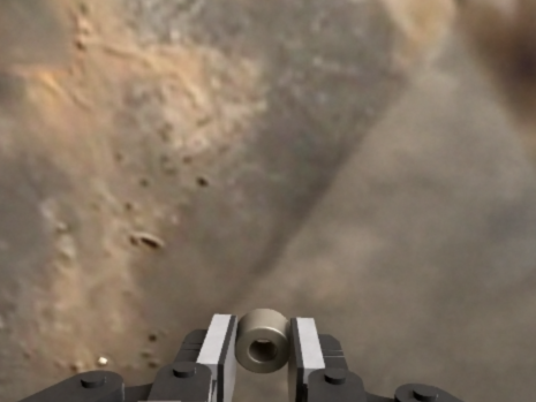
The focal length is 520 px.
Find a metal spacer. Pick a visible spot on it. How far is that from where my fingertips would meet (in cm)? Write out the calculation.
Where the fingertips would meet: at (261, 356), depth ≈ 15.4 cm
Metal spacer: at (274, 355), depth ≈ 15.4 cm
Forward = object depth - fingertip depth = 15.4 - 15.4 = 0.0 cm
Right of the fingertips ≈ 0.4 cm
Down from the fingertips ≈ 0.0 cm
Distance = √(forward² + right² + down²) = √(0.0² + 0.4² + 0.0²) = 0.4 cm
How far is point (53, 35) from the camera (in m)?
0.157
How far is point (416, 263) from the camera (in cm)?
18.7
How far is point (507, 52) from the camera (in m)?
0.155
